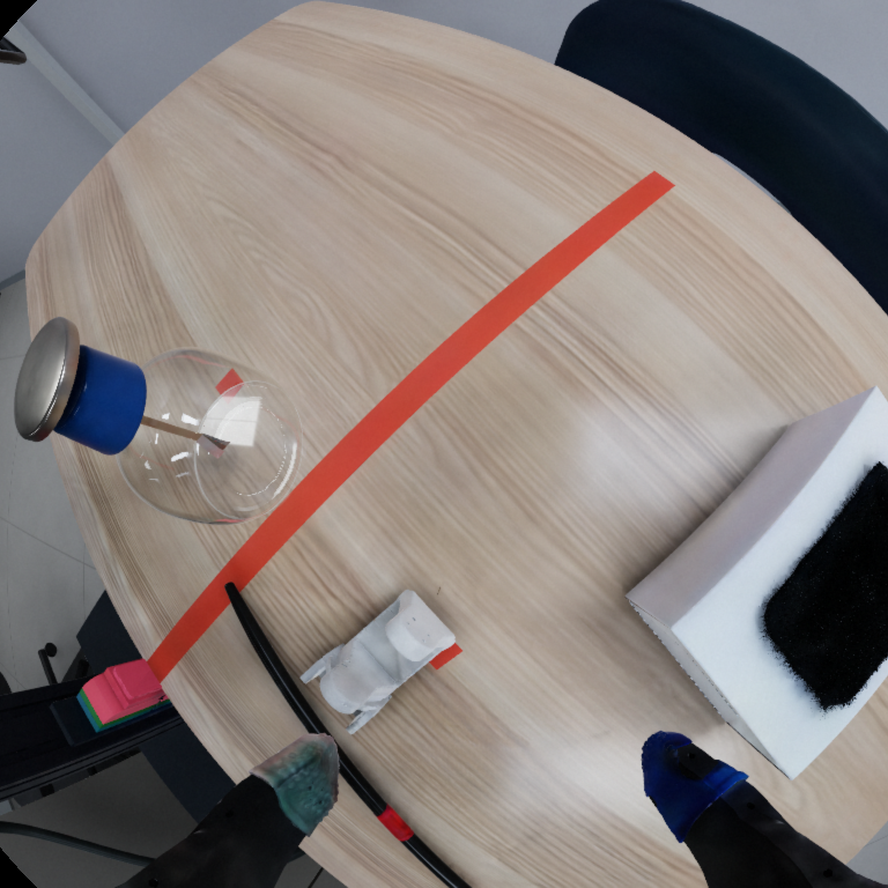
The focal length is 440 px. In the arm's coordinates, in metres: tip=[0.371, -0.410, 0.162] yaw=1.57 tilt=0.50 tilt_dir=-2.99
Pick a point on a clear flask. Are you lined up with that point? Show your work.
Clear flask: at (253, 453)
Spot straight below the gripper: (508, 636)
Gap right in the image ≈ -0.119 m
Gap up in the image ≈ 0.093 m
Image right, in the arm's axes = (cos(yaw), sin(yaw)) = (cos(1.57), sin(1.57)) = (0.001, 1.000)
Image up, in the arm's axes = (-sin(yaw), cos(yaw)) = (-1.000, 0.001)
Move = gap right × image right + gap up × image up = -0.119 × (0.001, 1.000) + 0.093 × (-1.000, 0.001) = (-0.093, -0.119) m
Target = tip + move = (0.371, -0.410) + (-0.093, -0.119) = (0.278, -0.529) m
Distance to move = √((-0.093)² + (-0.119)²) = 0.151 m
Lined up (within 0.02 m)? 0.151 ≥ 0.02, so no
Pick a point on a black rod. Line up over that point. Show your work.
Black rod: at (350, 778)
Spot straight below the gripper: (508, 636)
Gap right in the image ≈ -0.093 m
Gap up in the image ≈ -0.099 m
Image right, in the arm's axes = (cos(yaw), sin(yaw)) = (cos(1.57), sin(1.57)) = (0.001, 1.000)
Image up, in the arm's axes = (-sin(yaw), cos(yaw)) = (-1.000, 0.001)
Move = gap right × image right + gap up × image up = -0.093 × (0.001, 1.000) + (-0.099) × (-1.000, 0.001) = (0.099, -0.093) m
Target = tip + move = (0.371, -0.410) + (0.099, -0.093) = (0.470, -0.503) m
Distance to move = √(0.099² + (-0.093)²) = 0.136 m
Lined up before the move (within 0.02 m)? 0.136 ≥ 0.02, so no
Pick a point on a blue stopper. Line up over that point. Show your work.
Blue stopper: at (78, 375)
Spot straight below the gripper: (508, 636)
Gap right in the image ≈ -0.152 m
Gap up in the image ≈ 0.109 m
Image right, in the arm's axes = (cos(yaw), sin(yaw)) = (cos(1.57), sin(1.57)) = (0.001, 1.000)
Image up, in the arm's axes = (-sin(yaw), cos(yaw)) = (-1.000, 0.001)
Move = gap right × image right + gap up × image up = -0.152 × (0.001, 1.000) + 0.109 × (-1.000, 0.001) = (-0.109, -0.152) m
Target = tip + move = (0.371, -0.410) + (-0.109, -0.152) = (0.262, -0.562) m
Distance to move = √((-0.109)² + (-0.152)²) = 0.187 m
Lined up before the move (within 0.02 m)? 0.187 ≥ 0.02, so no
